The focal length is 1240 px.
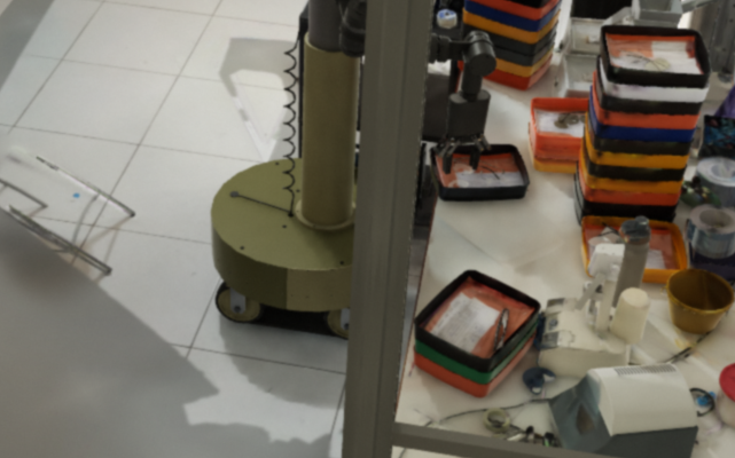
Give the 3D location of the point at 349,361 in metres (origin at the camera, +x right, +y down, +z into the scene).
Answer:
(-0.026, 0.190, 1.781)

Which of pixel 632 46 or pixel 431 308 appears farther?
pixel 632 46

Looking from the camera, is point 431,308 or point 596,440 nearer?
point 596,440

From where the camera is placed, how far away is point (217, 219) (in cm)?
374.4

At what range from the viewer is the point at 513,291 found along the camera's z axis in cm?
256.0

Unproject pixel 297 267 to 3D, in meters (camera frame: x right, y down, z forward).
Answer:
(-0.202, 0.111, 3.583)

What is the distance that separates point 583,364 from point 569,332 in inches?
2.79

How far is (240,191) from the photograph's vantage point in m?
3.861

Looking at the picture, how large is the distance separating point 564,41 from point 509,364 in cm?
130.3

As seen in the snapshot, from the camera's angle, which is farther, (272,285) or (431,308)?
(272,285)

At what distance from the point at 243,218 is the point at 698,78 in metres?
1.565

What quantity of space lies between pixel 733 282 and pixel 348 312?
1.314m

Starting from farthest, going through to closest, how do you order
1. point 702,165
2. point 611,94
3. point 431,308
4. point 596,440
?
1. point 702,165
2. point 611,94
3. point 431,308
4. point 596,440

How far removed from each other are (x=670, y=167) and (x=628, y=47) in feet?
0.937

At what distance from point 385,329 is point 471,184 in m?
1.330

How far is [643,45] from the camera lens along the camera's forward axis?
278.9cm

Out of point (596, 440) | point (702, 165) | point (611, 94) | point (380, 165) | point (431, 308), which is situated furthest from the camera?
point (702, 165)

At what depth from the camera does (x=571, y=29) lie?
3430mm

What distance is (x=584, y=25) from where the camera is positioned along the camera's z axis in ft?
11.440

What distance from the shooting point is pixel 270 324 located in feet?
12.741

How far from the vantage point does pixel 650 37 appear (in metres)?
2.793

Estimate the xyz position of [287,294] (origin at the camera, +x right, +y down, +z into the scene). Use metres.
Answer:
(-0.235, 0.193, 3.641)

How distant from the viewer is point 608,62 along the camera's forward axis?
2663 mm
